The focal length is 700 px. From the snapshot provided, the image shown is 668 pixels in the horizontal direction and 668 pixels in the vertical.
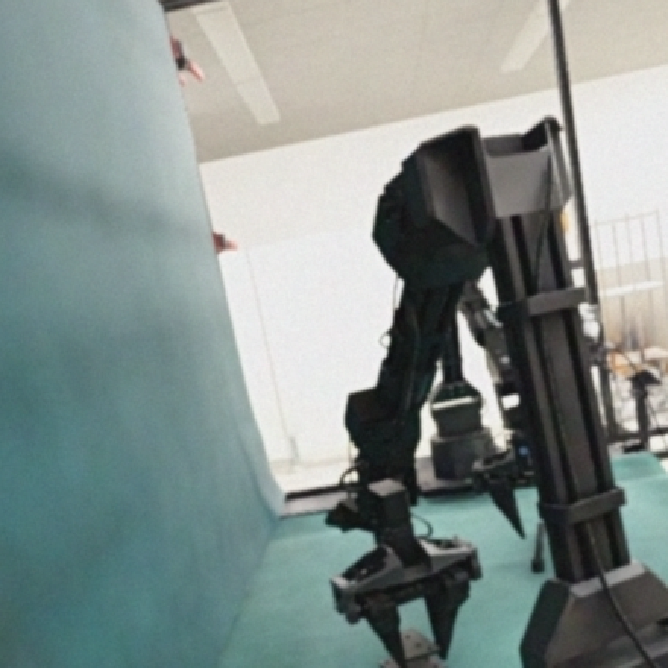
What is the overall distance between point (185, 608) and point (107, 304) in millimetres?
369

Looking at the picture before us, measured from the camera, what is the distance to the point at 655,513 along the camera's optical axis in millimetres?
997

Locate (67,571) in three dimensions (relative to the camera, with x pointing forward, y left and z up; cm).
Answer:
(57.3, 22.5, -20.1)

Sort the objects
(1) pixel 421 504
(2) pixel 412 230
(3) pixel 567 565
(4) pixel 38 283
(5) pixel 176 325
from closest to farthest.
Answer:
(3) pixel 567 565 → (2) pixel 412 230 → (4) pixel 38 283 → (5) pixel 176 325 → (1) pixel 421 504

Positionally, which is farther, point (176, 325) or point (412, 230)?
point (176, 325)

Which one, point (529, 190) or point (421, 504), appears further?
point (421, 504)

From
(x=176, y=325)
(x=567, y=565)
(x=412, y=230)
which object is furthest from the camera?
(x=176, y=325)

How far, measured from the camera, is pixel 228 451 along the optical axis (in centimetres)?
117.3

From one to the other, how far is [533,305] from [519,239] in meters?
0.04

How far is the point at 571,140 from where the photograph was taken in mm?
1397

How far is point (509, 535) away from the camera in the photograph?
102.4 centimetres

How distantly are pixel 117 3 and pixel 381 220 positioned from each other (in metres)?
0.88

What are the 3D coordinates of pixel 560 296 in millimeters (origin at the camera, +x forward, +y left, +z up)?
(379, -123, 19)

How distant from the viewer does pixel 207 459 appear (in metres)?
1.05

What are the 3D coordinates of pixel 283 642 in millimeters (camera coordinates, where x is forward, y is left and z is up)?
(816, 62, -379)

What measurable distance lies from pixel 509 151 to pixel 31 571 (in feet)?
1.49

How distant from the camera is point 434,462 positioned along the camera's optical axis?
1290 millimetres

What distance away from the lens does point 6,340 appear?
58.5 centimetres

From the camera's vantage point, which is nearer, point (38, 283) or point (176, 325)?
point (38, 283)

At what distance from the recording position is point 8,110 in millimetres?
692

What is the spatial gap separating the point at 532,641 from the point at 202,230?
3.698ft

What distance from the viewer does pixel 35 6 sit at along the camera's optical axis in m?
0.82

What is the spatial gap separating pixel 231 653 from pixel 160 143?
32.00 inches
